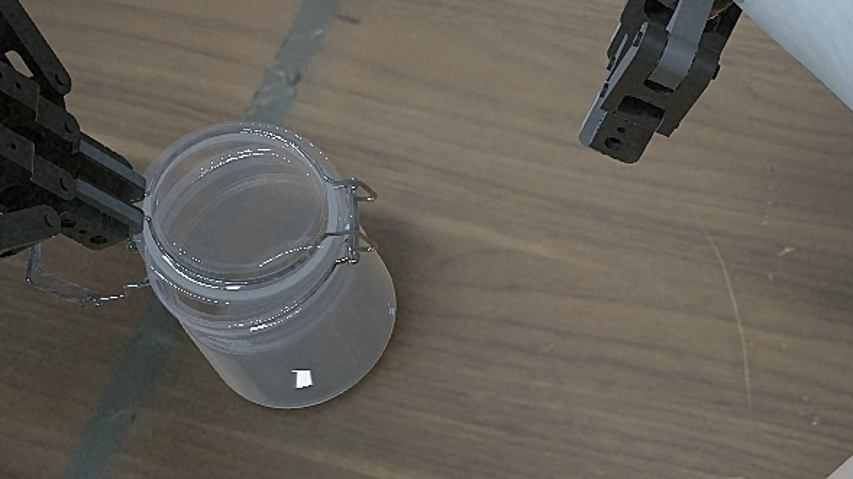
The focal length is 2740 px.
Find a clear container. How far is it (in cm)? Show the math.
Pixel: (232, 203)
Opposite edges: (188, 335), (295, 131)
Span in the image = √((295 − 188)² + (335 − 131)²) = 230 px
Actual span ≈ 9.1 cm
Depth = focal length × actual span / span in the image = 2740 × 9.1 / 230 = 108.4 cm
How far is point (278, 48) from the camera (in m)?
1.19
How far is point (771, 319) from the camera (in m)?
1.05
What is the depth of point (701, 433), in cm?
103.1
